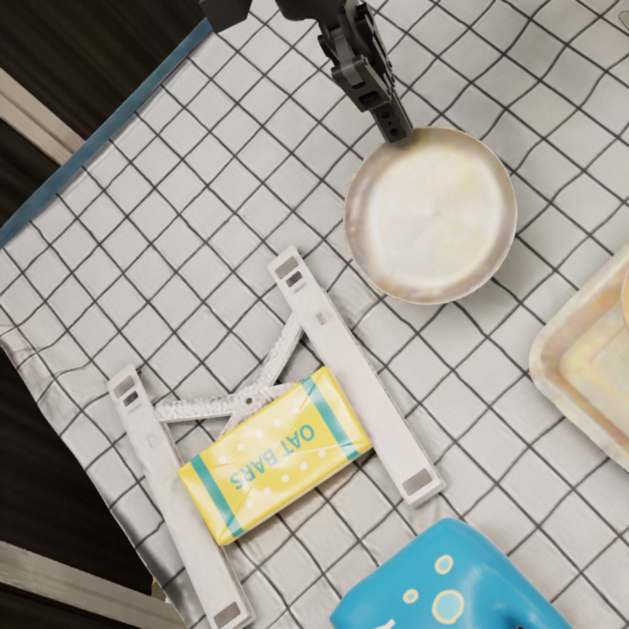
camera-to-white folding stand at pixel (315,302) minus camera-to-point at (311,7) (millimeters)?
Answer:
Around 167 millimeters deeper.
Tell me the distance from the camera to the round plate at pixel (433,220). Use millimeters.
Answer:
The camera is 973 millimeters from the round plate at pixel (433,220).
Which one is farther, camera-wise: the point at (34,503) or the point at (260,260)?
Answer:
The point at (34,503), by depth.
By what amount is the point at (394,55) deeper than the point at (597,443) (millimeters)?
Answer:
About 246 millimeters further away.
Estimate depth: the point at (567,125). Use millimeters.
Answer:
Close to 1036 millimeters.
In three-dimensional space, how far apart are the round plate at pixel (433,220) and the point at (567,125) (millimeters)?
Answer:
My estimate is 158 millimeters.
